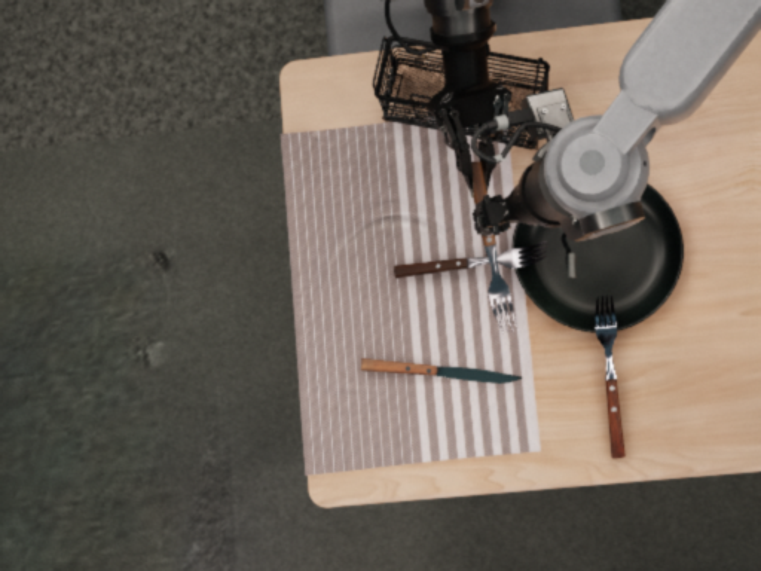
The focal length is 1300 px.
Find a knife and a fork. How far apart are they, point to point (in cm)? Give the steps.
Knife: at (396, 366), depth ≈ 166.6 cm
Fork: at (617, 443), depth ≈ 161.5 cm
Offset across the image ≈ 28.9 cm
Depth offset = 166.6 - 161.5 = 5.1 cm
Distance = √(offset across the image² + depth offset²) = √(28.9² + 5.1²) = 29.3 cm
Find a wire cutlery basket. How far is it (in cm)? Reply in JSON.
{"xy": [385, 110], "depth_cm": 168.9}
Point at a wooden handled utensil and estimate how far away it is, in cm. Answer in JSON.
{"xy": [501, 290], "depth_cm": 152.3}
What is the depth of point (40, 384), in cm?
235.3
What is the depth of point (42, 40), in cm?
246.4
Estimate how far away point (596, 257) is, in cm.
166.0
